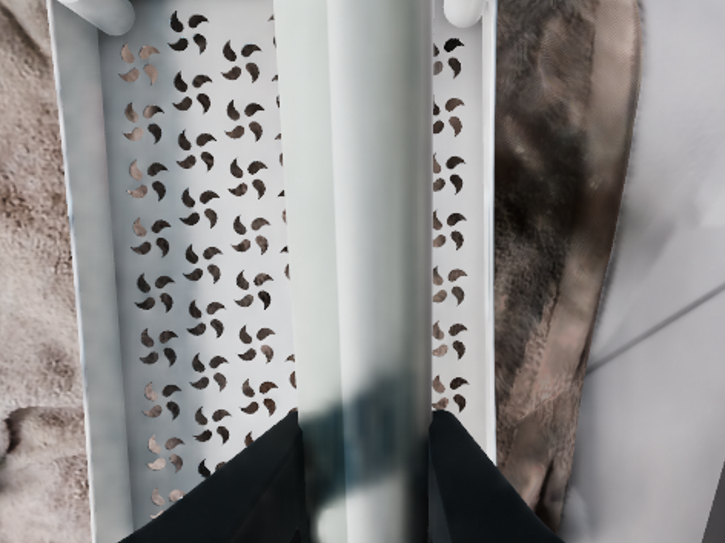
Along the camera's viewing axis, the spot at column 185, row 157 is 33.5 centimeters out.
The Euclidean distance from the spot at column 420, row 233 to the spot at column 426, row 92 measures 1.4 centimeters.
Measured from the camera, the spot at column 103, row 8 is 30.4 centimeters away.
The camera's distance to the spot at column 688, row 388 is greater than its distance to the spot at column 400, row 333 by 27.4 centimeters.
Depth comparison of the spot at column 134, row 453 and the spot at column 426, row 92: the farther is the spot at column 134, row 453.
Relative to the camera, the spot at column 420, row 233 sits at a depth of 6.7 centimeters.
